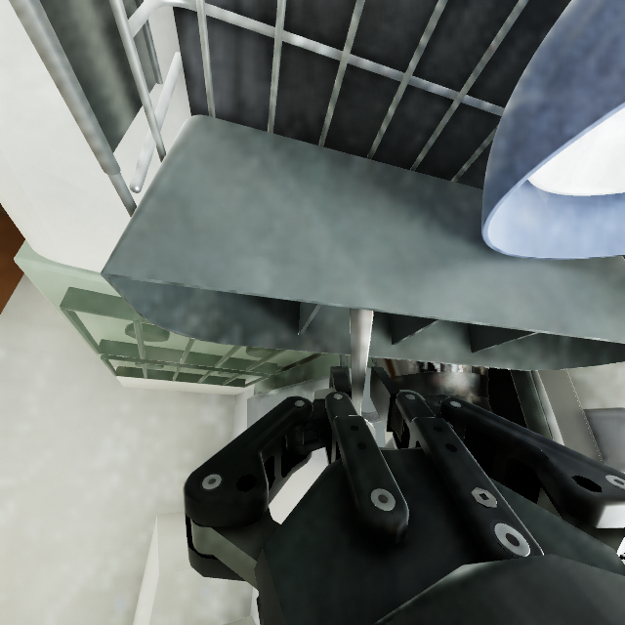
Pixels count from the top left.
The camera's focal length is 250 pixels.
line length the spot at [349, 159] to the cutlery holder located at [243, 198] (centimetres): 7
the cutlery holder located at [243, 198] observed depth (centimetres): 11
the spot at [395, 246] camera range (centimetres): 13
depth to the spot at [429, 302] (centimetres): 12
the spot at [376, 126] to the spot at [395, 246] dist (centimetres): 9
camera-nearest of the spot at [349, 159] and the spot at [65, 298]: spot at [349, 159]
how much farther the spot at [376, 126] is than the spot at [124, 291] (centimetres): 6
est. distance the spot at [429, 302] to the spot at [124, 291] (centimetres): 13
